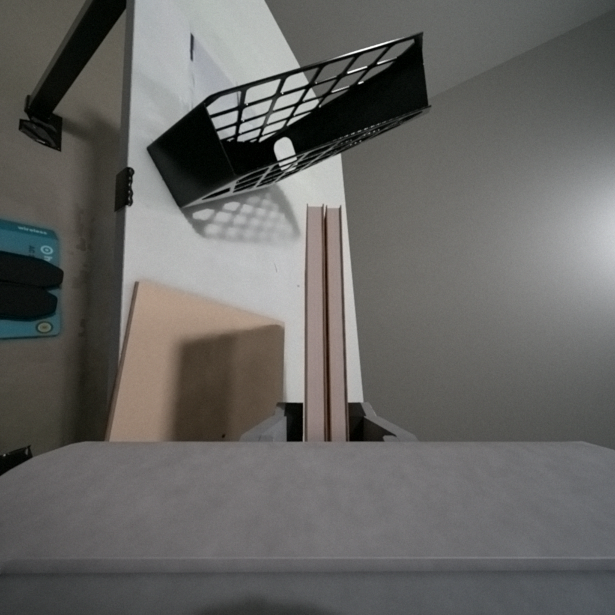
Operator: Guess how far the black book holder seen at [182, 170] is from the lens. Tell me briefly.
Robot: Approximately 27.9 centimeters.
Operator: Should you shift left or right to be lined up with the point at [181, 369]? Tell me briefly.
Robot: Looks like left.
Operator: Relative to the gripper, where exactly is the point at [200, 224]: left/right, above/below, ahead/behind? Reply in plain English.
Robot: 16.0 centimeters to the left, 15.8 centimeters up and 21.7 centimeters forward in the hand's frame.
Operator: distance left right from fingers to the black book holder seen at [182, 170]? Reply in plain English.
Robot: Roughly 15.3 centimeters to the left for the black book holder seen at [182, 170].
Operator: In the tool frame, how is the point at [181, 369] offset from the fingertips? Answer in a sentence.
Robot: The hand-frame displacement from the fingertips to the point at [181, 369] is 15.4 centimeters to the left, 2.4 centimeters down and 13.8 centimeters forward.
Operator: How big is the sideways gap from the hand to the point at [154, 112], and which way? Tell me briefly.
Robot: Just about 19.9 centimeters to the left.
